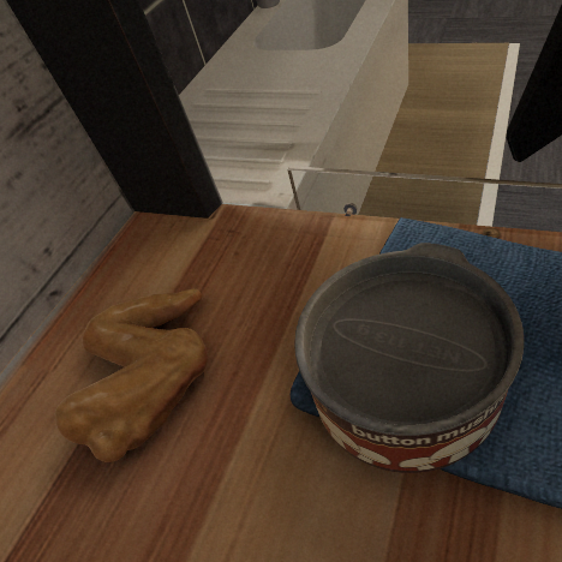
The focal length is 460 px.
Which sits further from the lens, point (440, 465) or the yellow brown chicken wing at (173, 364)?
The yellow brown chicken wing at (173, 364).
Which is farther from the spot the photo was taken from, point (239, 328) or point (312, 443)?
Point (239, 328).
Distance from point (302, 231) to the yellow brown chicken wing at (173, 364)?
9.6 cm.
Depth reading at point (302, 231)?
23.2 cm.
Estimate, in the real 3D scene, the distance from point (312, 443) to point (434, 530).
4.9 cm.
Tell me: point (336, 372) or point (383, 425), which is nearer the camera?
Point (383, 425).
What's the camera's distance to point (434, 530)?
12.3 cm.
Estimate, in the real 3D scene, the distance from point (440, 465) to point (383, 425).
3.2 cm.
